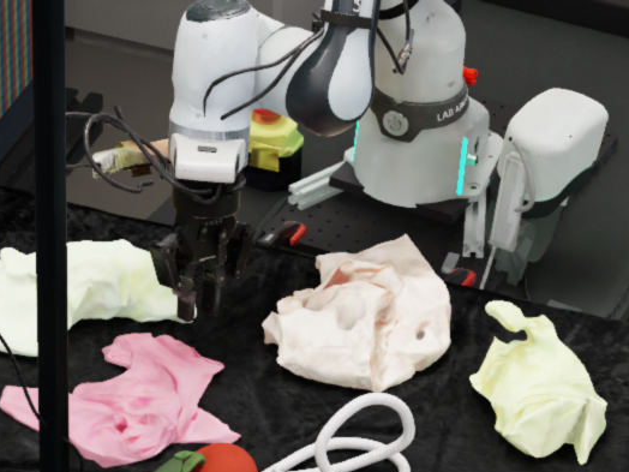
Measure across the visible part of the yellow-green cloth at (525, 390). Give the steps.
True span ≈ 10.7 cm
Opposite edges: (495, 413), (574, 354)
Span in the image = √((574 − 495)² + (413 − 354)²) = 99 px
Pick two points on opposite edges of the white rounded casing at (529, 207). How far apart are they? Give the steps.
True span ≈ 24.3 cm
Opposite edges: (506, 279), (569, 90)
Span in the image = √((569 − 506)² + (279 − 90)²) = 199 px
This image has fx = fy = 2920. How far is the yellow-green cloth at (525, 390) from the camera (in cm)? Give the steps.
Distance from the camera = focal length × true span ÷ span in the image = 2920 × 10.7 ÷ 99 = 315.6 cm
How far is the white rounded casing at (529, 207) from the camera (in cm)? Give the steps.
Distance from the camera = focal length × true span ÷ span in the image = 2920 × 24.3 ÷ 199 = 356.6 cm
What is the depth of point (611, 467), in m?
3.116
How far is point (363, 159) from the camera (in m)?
3.629
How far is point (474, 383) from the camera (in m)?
3.196
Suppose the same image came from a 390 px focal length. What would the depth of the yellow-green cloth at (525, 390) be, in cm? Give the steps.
Distance from the camera = focal length × true span ÷ span in the image = 390 × 10.7 ÷ 99 = 42.2 cm
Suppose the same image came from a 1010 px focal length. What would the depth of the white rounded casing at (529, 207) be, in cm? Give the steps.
Distance from the camera = focal length × true span ÷ span in the image = 1010 × 24.3 ÷ 199 = 123.3 cm
